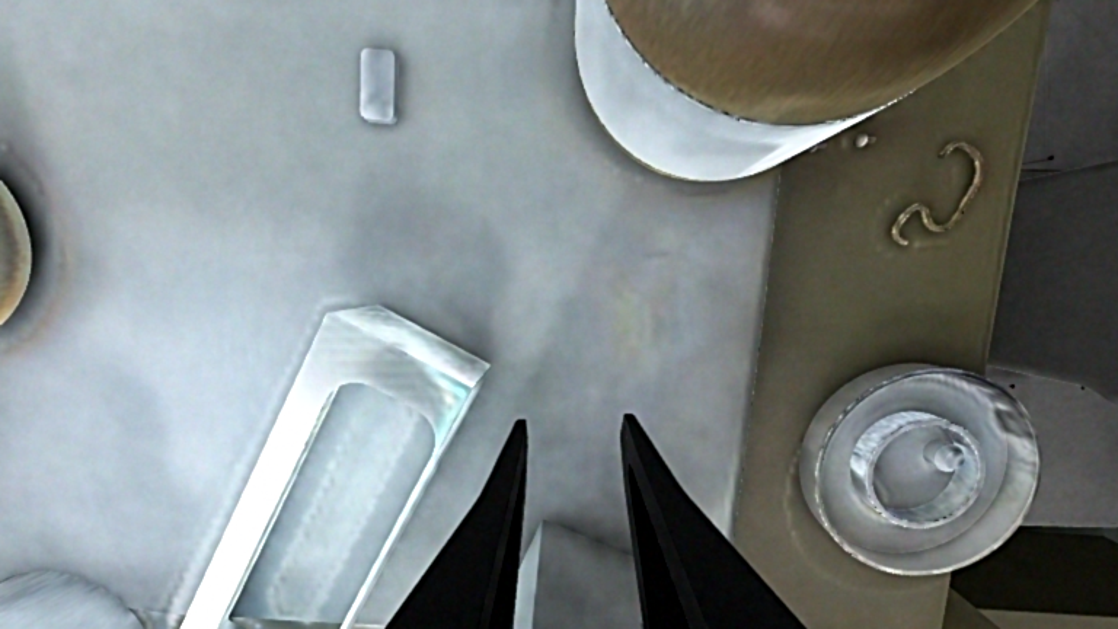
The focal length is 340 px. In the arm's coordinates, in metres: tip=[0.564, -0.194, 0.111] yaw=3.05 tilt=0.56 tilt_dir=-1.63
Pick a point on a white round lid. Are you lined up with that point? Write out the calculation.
White round lid: pixel (898, 453)
Where the gripper would land: (570, 359)
Offset right in the image: about 0.209 m
Offset up in the image: about -0.061 m
Image right, in the arm's axes = (cos(yaw), sin(yaw)) = (cos(3.05), sin(3.05)) = (-0.996, 0.091)
Image up, in the arm's axes = (-sin(yaw), cos(yaw)) = (-0.091, -0.996)
Move = offset right * image right + offset up * image up = 0.209 * (-0.996, 0.091) + (-0.061) * (-0.091, -0.996) = (-0.203, 0.080) m
Target = tip + move = (0.564, -0.194) + (-0.203, 0.080) = (0.361, -0.114) m
Length of the move = sqrt((-0.203)^2 + 0.080^2) = 0.218 m
Lined up (within 0.02 m)? 0.218 >= 0.02, so no
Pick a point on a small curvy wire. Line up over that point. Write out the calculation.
Small curvy wire: pixel (903, 240)
Where the gripper would land: (570, 359)
Offset right in the image: about 0.198 m
Offset up in the image: about 0.072 m
Image right, in the arm's axes = (cos(yaw), sin(yaw)) = (cos(3.05), sin(3.05)) = (-0.996, 0.091)
Image up, in the arm's axes = (-sin(yaw), cos(yaw)) = (-0.091, -0.996)
Move = offset right * image right + offset up * image up = 0.198 * (-0.996, 0.091) + 0.072 * (-0.091, -0.996) = (-0.204, -0.054) m
Target = tip + move = (0.564, -0.194) + (-0.204, -0.054) = (0.360, -0.248) m
Length of the move = sqrt((-0.204)^2 + (-0.054)^2) = 0.211 m
Already lined up (within 0.02 m)? 0.211 >= 0.02, so no
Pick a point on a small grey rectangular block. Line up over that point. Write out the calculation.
Small grey rectangular block: pixel (373, 73)
Where the gripper would land: (570, 359)
Offset right in the image: about -0.112 m
Offset up in the image: about 0.165 m
Image right, in the arm's axes = (cos(yaw), sin(yaw)) = (cos(3.05), sin(3.05)) = (-0.996, 0.091)
Image up, in the arm's axes = (-sin(yaw), cos(yaw)) = (-0.091, -0.996)
Move = offset right * image right + offset up * image up = -0.112 * (-0.996, 0.091) + 0.165 * (-0.091, -0.996) = (0.097, -0.175) m
Target = tip + move = (0.564, -0.194) + (0.097, -0.175) = (0.661, -0.369) m
Length of the move = sqrt(0.097^2 + (-0.175)^2) = 0.200 m
Already lined up (within 0.02 m)? 0.200 >= 0.02, so no
